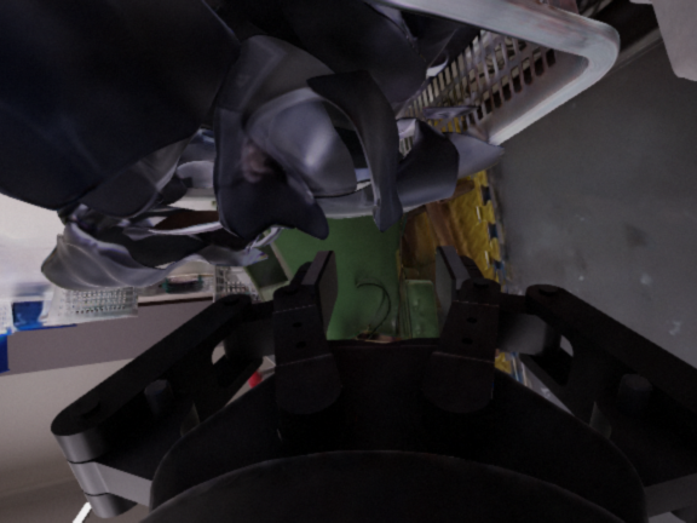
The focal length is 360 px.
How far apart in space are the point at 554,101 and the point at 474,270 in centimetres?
28.3

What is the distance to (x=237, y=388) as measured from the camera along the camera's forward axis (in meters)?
0.113

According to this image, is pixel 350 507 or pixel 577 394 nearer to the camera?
pixel 350 507

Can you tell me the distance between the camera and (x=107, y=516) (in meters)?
0.080

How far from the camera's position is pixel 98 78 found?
20.3 centimetres

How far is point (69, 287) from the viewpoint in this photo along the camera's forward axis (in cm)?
43.3

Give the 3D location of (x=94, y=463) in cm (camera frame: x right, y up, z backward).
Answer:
(-5.1, -4.0, -7.4)

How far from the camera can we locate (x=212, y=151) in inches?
14.63

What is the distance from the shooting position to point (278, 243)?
2.338ft

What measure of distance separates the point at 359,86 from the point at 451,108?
16.7cm

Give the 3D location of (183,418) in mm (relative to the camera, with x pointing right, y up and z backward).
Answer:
(-37, -35, -83)

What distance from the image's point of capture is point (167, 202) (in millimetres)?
421

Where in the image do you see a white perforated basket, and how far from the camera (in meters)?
(579, 49), 0.255 meters

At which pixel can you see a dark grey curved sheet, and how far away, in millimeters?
(318, 162), 305 millimeters

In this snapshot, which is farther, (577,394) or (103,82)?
(103,82)

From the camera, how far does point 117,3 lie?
200 mm

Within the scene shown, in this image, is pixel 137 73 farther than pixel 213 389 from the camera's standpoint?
Yes

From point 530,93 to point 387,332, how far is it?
525 mm
